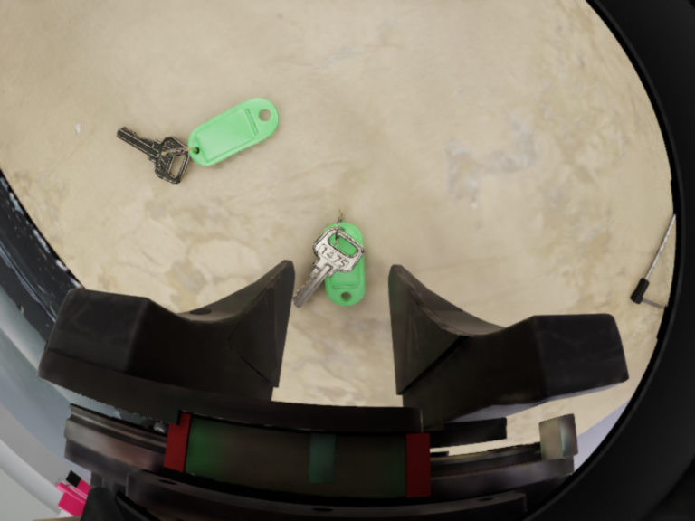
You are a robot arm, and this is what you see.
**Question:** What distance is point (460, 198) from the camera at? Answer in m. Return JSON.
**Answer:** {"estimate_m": 0.154}

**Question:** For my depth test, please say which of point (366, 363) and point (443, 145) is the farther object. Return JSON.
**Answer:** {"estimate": "point (366, 363)"}

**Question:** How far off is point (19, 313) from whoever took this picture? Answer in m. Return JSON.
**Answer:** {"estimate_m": 0.190}

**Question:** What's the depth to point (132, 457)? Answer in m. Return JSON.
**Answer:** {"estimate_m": 0.031}

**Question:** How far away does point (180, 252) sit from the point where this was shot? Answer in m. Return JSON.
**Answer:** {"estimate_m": 0.169}

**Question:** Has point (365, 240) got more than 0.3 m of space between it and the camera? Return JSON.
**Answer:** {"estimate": false}

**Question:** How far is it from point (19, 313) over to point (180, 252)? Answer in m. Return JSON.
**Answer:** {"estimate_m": 0.235}

